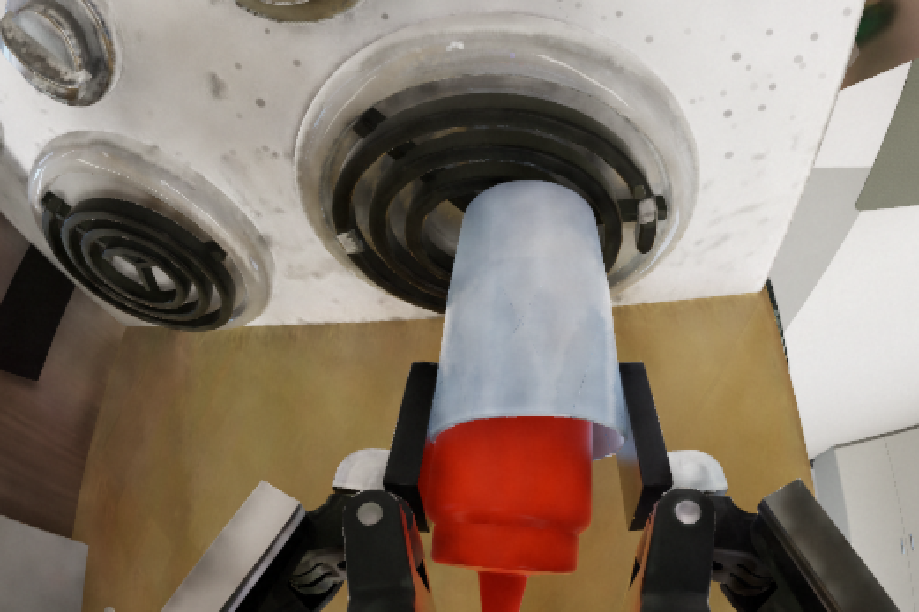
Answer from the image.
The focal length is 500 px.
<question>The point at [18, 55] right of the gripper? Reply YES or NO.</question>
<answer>NO</answer>
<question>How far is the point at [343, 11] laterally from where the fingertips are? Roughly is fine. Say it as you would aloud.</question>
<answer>left four centimetres</answer>
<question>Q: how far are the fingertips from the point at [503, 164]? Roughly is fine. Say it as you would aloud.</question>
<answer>six centimetres</answer>
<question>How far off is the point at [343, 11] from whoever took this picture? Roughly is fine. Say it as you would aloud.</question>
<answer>ten centimetres</answer>
